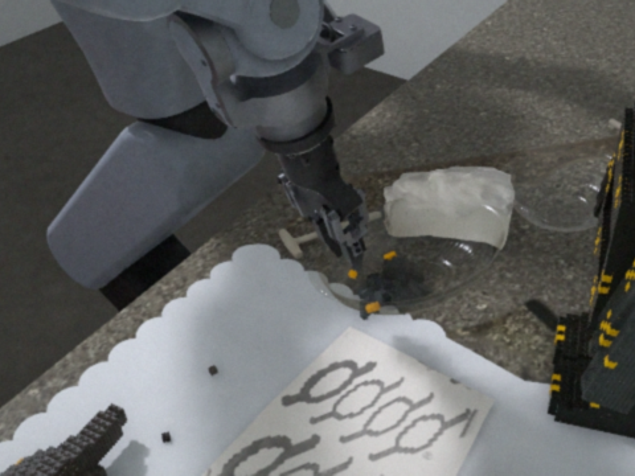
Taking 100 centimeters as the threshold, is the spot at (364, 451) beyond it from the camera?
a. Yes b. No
b.

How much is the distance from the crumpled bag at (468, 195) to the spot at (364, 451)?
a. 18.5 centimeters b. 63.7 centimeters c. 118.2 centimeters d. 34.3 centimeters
d.

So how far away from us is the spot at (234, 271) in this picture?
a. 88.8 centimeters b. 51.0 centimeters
a.

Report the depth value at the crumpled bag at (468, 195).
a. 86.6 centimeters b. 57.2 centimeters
a.

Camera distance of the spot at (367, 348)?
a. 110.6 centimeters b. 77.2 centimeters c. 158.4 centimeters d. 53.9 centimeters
b.

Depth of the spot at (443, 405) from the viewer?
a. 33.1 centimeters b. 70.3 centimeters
b.

